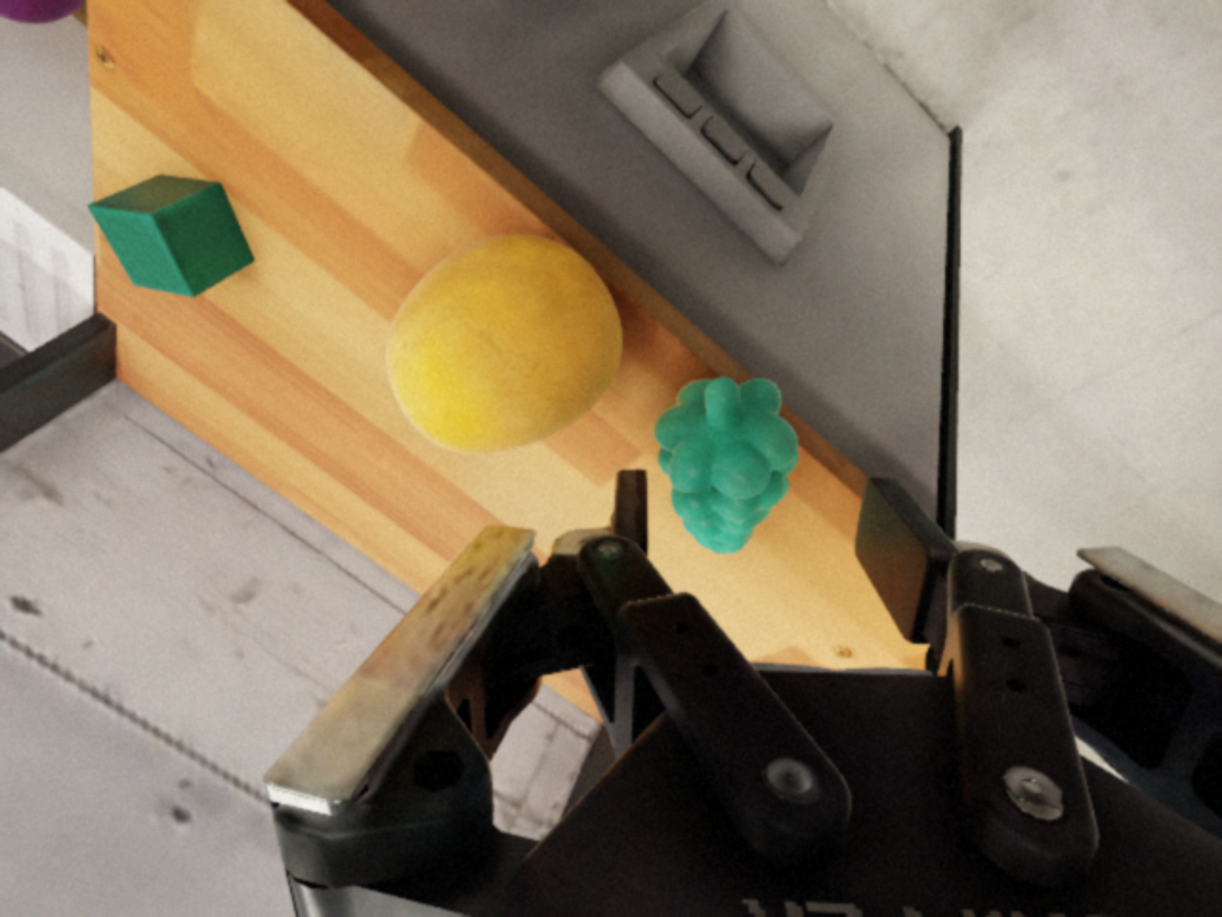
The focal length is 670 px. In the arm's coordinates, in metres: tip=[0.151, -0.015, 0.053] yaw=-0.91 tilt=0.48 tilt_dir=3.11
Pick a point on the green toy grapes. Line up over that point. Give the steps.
Green toy grapes: at (713, 457)
Where the gripper would land: (759, 468)
Error right in the picture ≈ -0.013 m
Error up in the picture ≈ 0.000 m
Picture right, in the arm's axes = (cos(yaw), sin(yaw)) = (cos(-0.91), sin(-0.91)) = (0.614, -0.790)
Picture up, in the arm's axes = (-sin(yaw), cos(yaw)) = (0.790, 0.614)
Move = error right × picture right + error up × picture up = -0.013 × (0.614, -0.790) + 0.000 × (0.790, 0.614) = (-0.008, 0.010) m
New position = tip + move = (0.151, -0.015) + (-0.008, 0.010) = (0.143, -0.005) m
Length of the move = √((-0.008)² + 0.010²) = 0.013 m
Lined up before moving (within 0.02 m)? 0.013 < 0.02, so yes
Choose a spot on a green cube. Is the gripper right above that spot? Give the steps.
Green cube: at (134, 220)
Where the gripper would land: (759, 468)
Error right in the picture ≈ -0.211 m
Error up in the picture ≈ 0.028 m
Picture right, in the arm's axes = (cos(yaw), sin(yaw)) = (cos(-0.91), sin(-0.91)) = (0.614, -0.790)
Picture up, in the arm's axes = (-sin(yaw), cos(yaw)) = (0.790, 0.614)
Move = error right × picture right + error up × picture up = -0.211 × (0.614, -0.790) + 0.028 × (0.790, 0.614) = (-0.107, 0.184) m
New position = tip + move = (0.151, -0.015) + (-0.107, 0.184) = (0.044, 0.169) m
Length of the move = √((-0.107)² + 0.184²) = 0.213 m
Lined up (within 0.02 m)? 0.213 ≥ 0.02, so no
